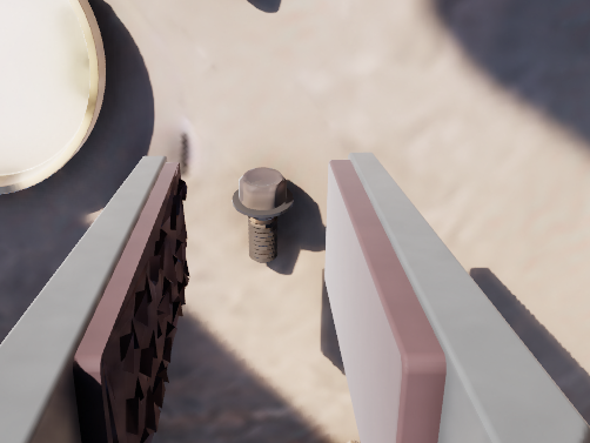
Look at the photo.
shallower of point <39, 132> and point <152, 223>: Point <152, 223>
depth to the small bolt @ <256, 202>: 121 mm
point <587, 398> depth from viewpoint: 154 mm
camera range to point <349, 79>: 124 mm
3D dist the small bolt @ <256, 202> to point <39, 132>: 43 mm
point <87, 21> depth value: 110 mm
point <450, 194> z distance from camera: 133 mm
